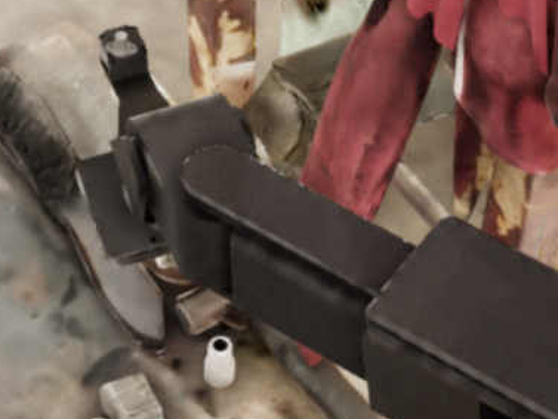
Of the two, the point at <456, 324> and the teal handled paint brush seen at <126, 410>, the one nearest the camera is the point at <456, 324>.
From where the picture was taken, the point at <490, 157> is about 1.57 meters away.
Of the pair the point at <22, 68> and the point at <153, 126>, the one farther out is the point at <22, 68>.
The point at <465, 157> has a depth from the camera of 1.59 meters.
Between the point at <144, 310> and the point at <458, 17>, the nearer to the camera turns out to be the point at <458, 17>.
